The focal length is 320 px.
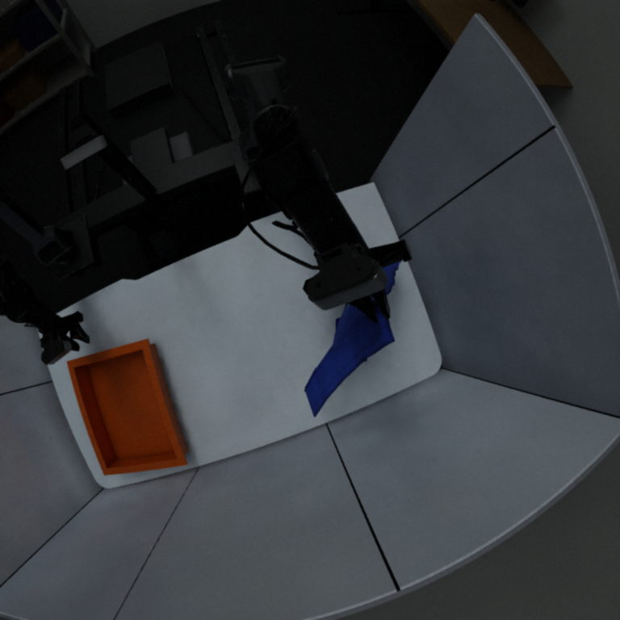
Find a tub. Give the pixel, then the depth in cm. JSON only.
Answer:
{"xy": [132, 390], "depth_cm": 81.8}

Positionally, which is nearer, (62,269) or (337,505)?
(337,505)

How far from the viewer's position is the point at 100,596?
0.292 metres

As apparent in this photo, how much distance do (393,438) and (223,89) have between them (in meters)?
1.114

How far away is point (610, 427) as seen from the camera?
297 millimetres

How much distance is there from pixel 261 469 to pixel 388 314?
517 mm

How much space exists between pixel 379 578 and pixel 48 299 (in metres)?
2.064

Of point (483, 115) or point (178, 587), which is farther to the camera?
point (483, 115)

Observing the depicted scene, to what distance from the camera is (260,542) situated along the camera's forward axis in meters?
0.412

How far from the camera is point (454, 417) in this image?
59.3 centimetres

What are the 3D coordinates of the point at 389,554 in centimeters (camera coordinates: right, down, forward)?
(9.7, 29.7, 30.6)

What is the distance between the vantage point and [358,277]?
29.8 centimetres

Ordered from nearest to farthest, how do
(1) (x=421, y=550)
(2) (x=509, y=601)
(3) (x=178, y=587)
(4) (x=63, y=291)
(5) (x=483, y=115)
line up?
(1) (x=421, y=550) → (3) (x=178, y=587) → (5) (x=483, y=115) → (2) (x=509, y=601) → (4) (x=63, y=291)

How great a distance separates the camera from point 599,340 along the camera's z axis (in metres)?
0.326

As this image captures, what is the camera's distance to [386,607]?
673mm

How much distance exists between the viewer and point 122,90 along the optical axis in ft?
2.569

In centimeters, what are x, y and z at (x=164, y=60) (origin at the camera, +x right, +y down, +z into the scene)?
(-50.2, -85.8, 79.8)

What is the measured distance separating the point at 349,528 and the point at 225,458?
557 mm
